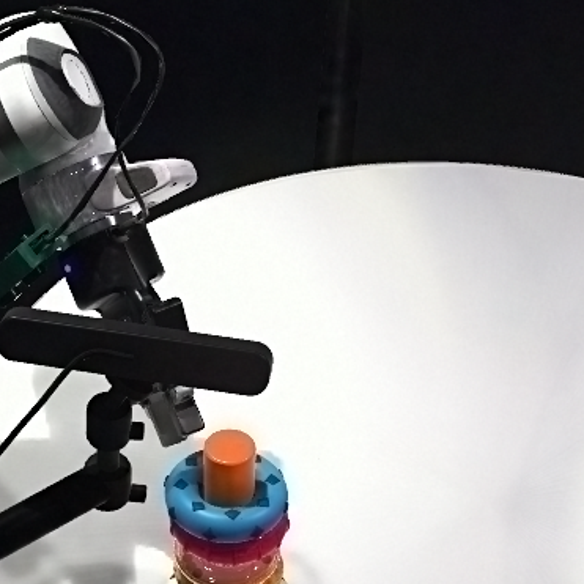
How much distance separates the camera from point (125,87)? Roughly is fine.
13 ft
Identify whichever of the blue ring at (189,507) and point (455,118) lies farther from the camera.
Point (455,118)
Give me the depth of point (520,224). Roughly is fine.
10 ft
What's the range from the camera to point (480,515)? Roughly is fine.
9 ft
